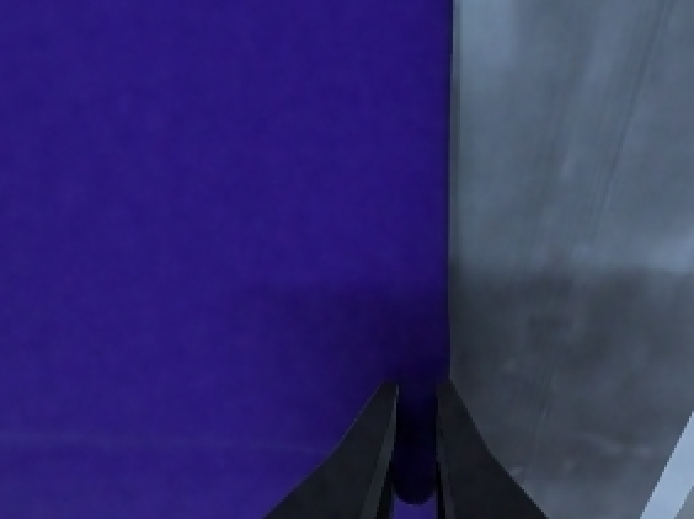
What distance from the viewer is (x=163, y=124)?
0.303 ft

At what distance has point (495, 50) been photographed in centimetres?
7.9

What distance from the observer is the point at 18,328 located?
124 mm

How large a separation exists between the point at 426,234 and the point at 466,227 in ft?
0.035

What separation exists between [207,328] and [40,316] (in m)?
0.037

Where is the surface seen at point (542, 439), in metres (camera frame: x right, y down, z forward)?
(0.058, 0.050, 0.123)

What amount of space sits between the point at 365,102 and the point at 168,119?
35 millimetres

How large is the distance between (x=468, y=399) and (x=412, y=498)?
32 mm

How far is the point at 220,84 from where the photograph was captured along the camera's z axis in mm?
87

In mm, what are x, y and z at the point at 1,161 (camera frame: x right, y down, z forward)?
(-60, -18, 103)

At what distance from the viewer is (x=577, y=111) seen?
8.1 centimetres

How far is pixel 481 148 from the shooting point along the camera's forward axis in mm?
88

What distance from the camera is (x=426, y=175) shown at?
0.284 ft

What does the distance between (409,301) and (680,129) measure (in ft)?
0.205

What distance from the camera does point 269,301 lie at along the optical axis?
107 mm

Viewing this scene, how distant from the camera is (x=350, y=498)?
2.53 inches

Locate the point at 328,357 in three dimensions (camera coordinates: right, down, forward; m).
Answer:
(-0.001, 0.022, 0.109)
